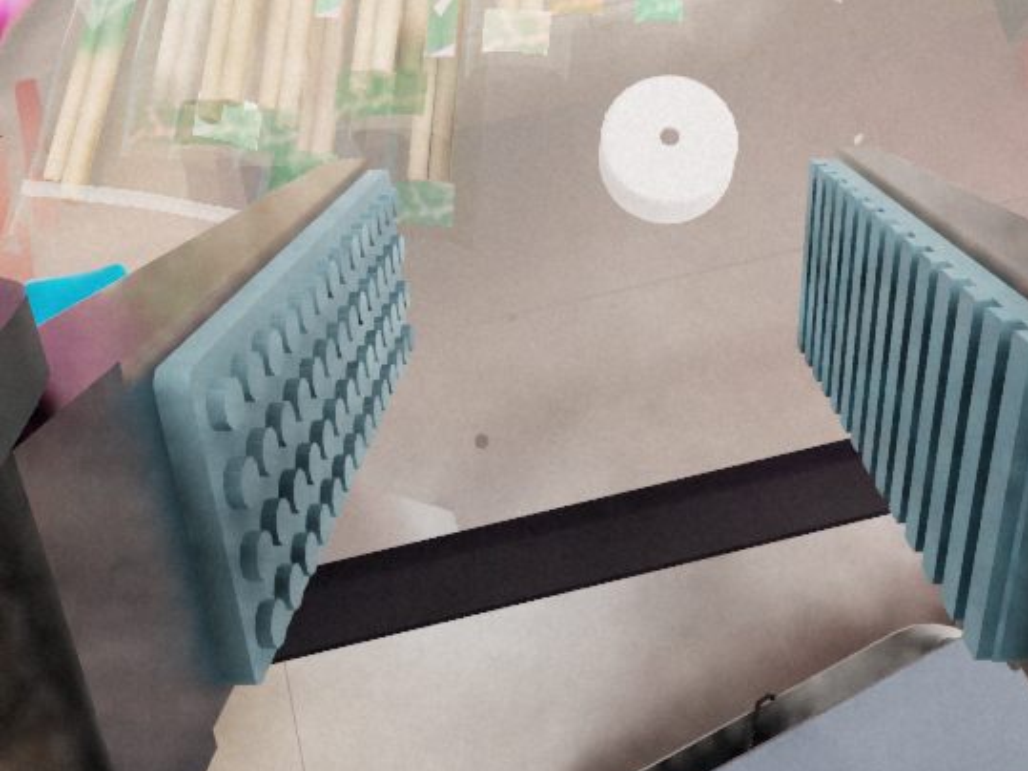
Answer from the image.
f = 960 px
**Question:** Does a 4.9cm opening suffice to grasp the white bottle cap at pixel (628, 151) across its width? Reply YES or NO.
**Answer:** YES

**Question:** How far away from the viewer does the white bottle cap at pixel (628, 151) sit?
**Answer:** 20.6cm

